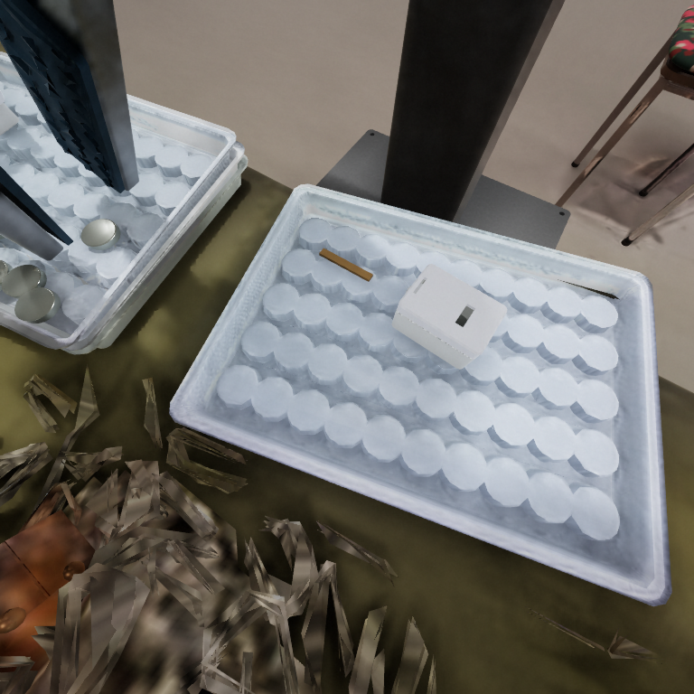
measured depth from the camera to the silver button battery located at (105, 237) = 9.5cm.
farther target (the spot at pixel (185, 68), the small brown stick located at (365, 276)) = The spot at pixel (185, 68).
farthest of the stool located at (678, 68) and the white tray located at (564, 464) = The stool.
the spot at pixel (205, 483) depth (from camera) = 8.0cm.
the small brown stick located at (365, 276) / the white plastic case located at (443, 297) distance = 2.9cm.
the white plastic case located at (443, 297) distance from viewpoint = 8.3cm.
